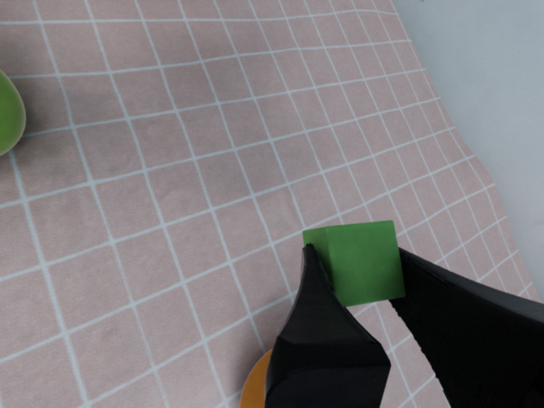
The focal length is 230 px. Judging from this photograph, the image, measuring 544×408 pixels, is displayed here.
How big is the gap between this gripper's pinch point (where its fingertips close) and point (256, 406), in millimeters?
113

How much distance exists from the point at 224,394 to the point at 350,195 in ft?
0.683

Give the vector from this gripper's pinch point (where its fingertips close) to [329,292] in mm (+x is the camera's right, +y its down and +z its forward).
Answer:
(-21, -1, -46)

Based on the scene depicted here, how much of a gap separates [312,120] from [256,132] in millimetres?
67

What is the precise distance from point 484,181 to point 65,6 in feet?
1.621

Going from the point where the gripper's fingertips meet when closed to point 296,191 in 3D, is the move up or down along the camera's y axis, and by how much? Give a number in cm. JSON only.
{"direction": "up", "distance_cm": 4.1}

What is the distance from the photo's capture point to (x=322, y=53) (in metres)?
0.277

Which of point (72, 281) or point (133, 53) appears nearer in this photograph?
point (72, 281)

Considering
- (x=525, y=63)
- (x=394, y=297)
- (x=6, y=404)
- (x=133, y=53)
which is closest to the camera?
(x=394, y=297)

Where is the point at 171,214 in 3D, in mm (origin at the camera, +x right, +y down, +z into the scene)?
(-81, 9, 187)

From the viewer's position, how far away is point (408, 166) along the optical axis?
284mm

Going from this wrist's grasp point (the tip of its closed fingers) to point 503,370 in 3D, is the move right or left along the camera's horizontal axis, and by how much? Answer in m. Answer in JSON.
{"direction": "right", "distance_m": 0.022}

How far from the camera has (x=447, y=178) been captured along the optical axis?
0.299 meters

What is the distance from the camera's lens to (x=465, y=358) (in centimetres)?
7.2

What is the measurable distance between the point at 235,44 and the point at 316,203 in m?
0.186

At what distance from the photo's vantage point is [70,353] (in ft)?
0.494

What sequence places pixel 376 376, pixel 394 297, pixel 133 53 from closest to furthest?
pixel 376 376 → pixel 394 297 → pixel 133 53

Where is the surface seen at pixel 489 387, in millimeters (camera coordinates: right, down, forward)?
(61, 51, 64)

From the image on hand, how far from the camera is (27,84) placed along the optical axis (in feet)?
0.570

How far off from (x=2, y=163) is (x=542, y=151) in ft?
1.726

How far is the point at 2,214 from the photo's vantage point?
0.505 ft

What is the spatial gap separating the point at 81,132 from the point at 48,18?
103 millimetres

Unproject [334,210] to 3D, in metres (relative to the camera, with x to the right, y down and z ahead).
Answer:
(0.065, 0.006, 0.238)

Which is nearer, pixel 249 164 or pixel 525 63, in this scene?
pixel 249 164

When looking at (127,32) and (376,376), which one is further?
(127,32)

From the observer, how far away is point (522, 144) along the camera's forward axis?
0.290 m

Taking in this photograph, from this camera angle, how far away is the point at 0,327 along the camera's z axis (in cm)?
14.3
